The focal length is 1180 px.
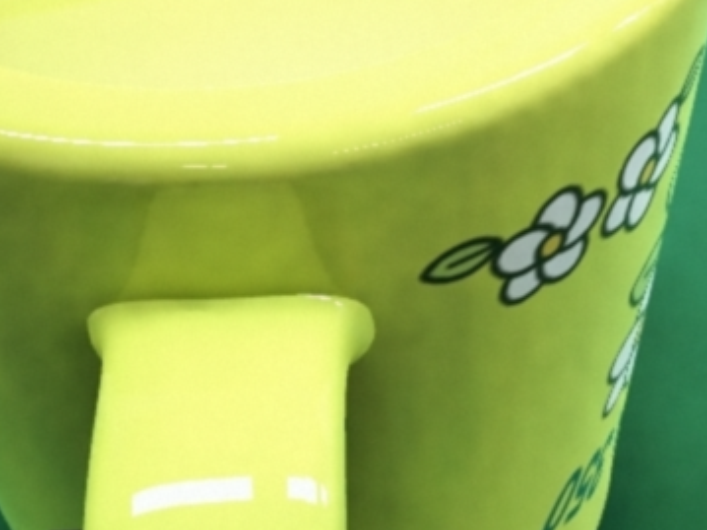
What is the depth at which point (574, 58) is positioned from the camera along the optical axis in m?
0.077

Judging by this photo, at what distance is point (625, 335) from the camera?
115mm

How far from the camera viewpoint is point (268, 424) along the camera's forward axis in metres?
0.074

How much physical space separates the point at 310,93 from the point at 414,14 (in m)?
0.014

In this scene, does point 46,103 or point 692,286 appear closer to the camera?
point 46,103

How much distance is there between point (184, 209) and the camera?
0.075 metres

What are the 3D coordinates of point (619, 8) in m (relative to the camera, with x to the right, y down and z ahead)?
(0.018, -0.017, 0.079)

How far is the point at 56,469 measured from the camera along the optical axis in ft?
0.349

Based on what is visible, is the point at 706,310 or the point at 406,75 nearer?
the point at 406,75

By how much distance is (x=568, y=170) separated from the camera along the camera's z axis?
83 millimetres

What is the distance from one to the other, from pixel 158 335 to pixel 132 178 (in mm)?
12

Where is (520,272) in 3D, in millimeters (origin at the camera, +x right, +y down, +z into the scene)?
(13, 1, 89)

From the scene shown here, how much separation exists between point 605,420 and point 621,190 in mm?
42

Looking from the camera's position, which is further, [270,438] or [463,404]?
[463,404]

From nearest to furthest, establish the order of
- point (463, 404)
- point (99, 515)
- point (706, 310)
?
point (99, 515)
point (463, 404)
point (706, 310)

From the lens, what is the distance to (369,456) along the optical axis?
0.325 feet

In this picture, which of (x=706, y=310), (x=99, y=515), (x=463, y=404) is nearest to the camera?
(x=99, y=515)

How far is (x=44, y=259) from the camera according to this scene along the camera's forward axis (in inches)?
3.17

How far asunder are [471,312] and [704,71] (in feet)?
0.475

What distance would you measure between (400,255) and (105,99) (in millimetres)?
22

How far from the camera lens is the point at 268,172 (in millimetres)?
73

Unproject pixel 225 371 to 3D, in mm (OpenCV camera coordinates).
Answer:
(-8, 7, 77)
